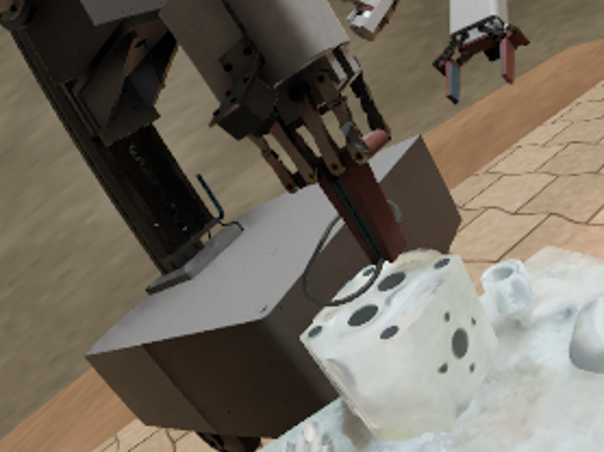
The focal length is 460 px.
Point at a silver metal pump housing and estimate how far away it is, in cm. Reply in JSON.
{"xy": [394, 368], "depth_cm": 26.8}
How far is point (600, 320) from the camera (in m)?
0.233
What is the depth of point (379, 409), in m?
0.289
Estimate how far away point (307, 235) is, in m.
0.625
